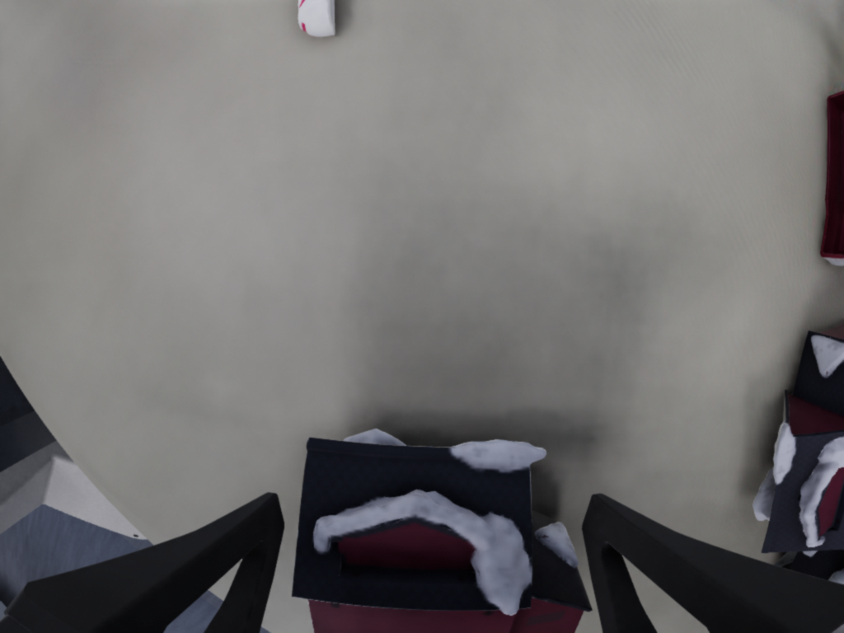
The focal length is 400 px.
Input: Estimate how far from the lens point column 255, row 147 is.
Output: Around 11.9 cm.
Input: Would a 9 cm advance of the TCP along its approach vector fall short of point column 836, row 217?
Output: no
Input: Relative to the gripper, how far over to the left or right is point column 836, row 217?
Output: Just about 19.0 cm right.
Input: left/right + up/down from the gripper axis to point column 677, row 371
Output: You'd move 9.1 cm right and 2.8 cm up.
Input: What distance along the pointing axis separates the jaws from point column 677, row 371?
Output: About 3.6 cm.
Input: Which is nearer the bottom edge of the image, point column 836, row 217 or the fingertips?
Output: The fingertips are nearer the bottom of the image than point column 836, row 217.
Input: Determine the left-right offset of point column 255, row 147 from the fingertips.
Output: That's 6.1 cm left.
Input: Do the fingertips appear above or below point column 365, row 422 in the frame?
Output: In the frame, the fingertips are below point column 365, row 422.
